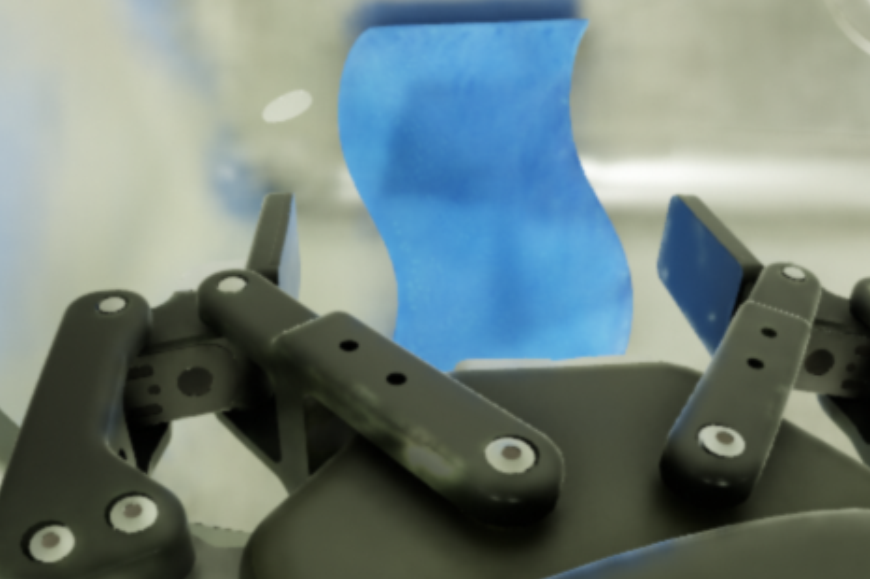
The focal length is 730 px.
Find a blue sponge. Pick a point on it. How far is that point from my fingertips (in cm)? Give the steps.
Where the fingertips would meet: at (480, 207), depth ≈ 17.3 cm
Blue sponge: at (475, 266), depth ≈ 19.8 cm
Forward = object depth − fingertip depth = 19.8 − 17.3 = 2.5 cm
Right of the fingertips ≈ 0.2 cm
Down from the fingertips ≈ 1.5 cm
Straight-line distance = √(forward² + right² + down²) = √(2.5² + 0.2² + 1.5²) = 2.9 cm
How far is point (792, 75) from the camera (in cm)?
21.3
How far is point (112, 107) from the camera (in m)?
0.19
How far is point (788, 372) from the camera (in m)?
0.09
